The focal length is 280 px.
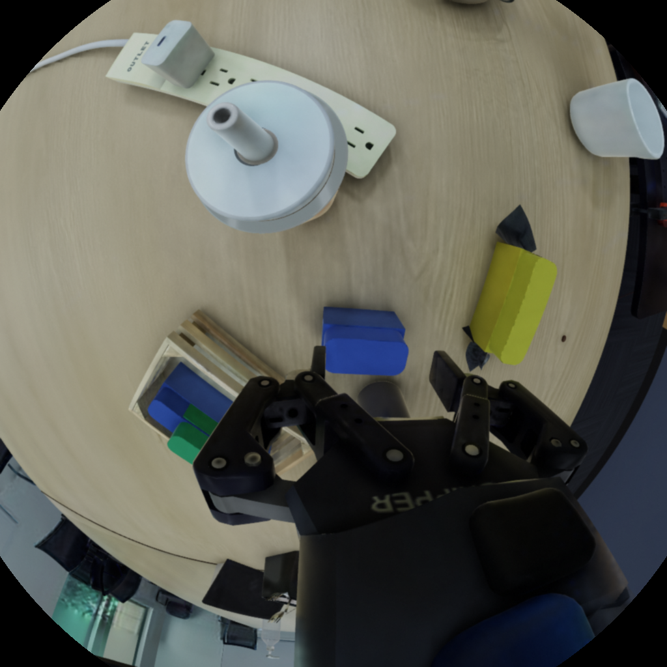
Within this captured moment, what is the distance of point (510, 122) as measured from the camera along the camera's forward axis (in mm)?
163

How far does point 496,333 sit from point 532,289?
1.95 inches

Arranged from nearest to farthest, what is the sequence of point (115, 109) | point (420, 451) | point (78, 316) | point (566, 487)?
point (566, 487) < point (420, 451) < point (115, 109) < point (78, 316)

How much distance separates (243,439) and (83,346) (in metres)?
0.331

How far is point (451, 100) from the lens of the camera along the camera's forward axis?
0.522ft

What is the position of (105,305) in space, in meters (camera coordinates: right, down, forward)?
(-0.247, -0.030, 0.226)

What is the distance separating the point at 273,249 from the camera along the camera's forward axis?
21.5 cm

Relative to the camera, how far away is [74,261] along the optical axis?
20.2 centimetres

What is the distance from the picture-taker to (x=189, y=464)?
0.328 m

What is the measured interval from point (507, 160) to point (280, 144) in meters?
0.236

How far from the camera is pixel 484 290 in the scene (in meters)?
0.228

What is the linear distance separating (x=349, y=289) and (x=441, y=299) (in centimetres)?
8.4

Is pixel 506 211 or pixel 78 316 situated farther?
pixel 78 316

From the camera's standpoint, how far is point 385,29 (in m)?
0.129

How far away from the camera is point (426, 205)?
0.201 metres

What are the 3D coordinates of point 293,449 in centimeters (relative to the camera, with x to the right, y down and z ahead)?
(-4.0, 11.5, 25.7)

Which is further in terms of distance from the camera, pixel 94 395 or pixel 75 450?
pixel 75 450
